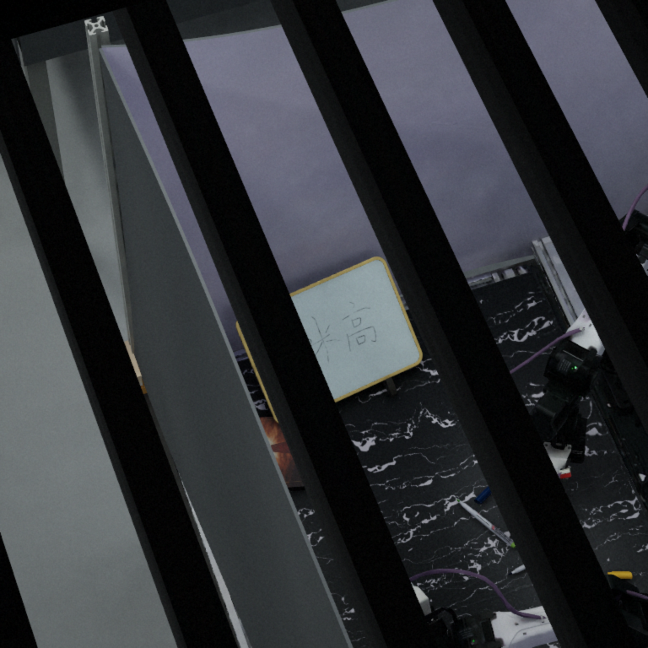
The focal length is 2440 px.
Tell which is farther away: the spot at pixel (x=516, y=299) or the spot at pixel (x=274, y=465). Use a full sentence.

Depth comparison of the spot at pixel (x=516, y=299) and the spot at pixel (x=274, y=465): the farther is the spot at pixel (x=516, y=299).

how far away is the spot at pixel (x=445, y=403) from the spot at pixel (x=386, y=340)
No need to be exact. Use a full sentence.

The distance of the spot at pixel (x=386, y=340) from the spot at pixel (x=445, y=403) is about 16 centimetres.

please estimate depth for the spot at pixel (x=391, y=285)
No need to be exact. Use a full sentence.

The range from the camera to the spot at pixel (x=391, y=285) is 439 centimetres.

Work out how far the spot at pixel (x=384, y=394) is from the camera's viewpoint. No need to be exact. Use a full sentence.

Measured from the camera, the spot at pixel (x=384, y=394) is 440 centimetres away.

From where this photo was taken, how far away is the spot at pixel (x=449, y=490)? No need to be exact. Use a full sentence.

The spot at pixel (x=449, y=490) is at a depth of 429 centimetres.

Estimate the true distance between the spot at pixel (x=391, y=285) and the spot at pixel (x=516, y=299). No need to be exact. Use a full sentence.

The straight-line distance between the spot at pixel (x=391, y=285) and the spot at pixel (x=516, y=299) is 26 centimetres.

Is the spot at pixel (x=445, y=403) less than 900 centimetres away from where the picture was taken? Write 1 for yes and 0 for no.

1

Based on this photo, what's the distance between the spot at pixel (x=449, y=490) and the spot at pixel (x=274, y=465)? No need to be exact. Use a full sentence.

Taking depth into account, the spot at pixel (x=449, y=490) and the spot at pixel (x=274, y=465) are 108 centimetres apart.

